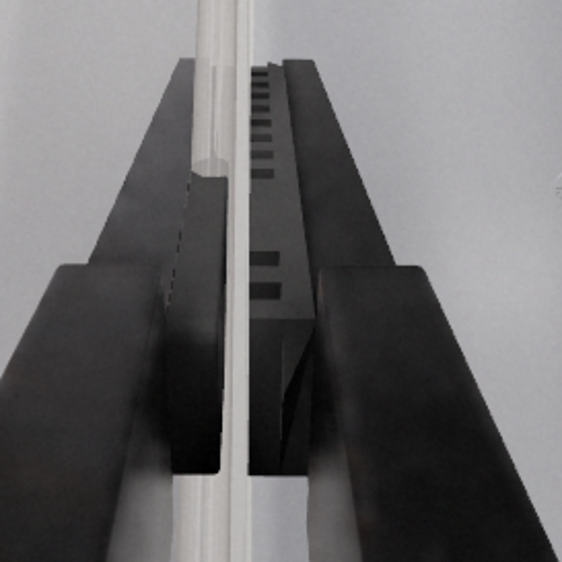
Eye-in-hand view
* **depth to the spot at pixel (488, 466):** 0.032 m
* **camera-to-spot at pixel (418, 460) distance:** 0.033 m
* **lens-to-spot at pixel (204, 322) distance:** 0.048 m
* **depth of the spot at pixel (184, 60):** 0.093 m
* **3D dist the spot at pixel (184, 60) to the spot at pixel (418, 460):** 0.071 m
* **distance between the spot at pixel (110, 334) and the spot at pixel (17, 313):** 0.138 m
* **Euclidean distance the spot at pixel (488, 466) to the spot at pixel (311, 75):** 0.064 m
